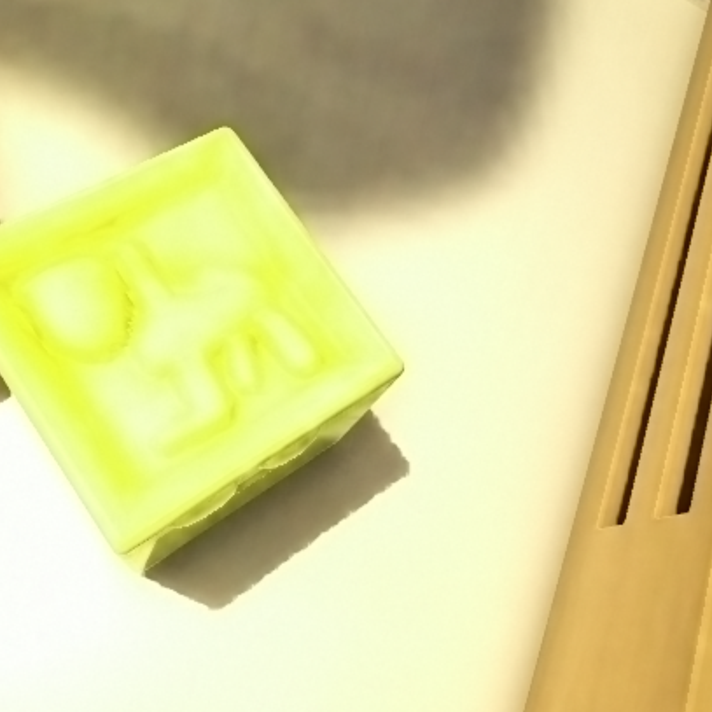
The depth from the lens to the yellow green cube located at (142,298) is 110 millimetres.
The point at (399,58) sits 206 millimetres from the camera.
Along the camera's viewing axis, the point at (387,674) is 149 millimetres out.
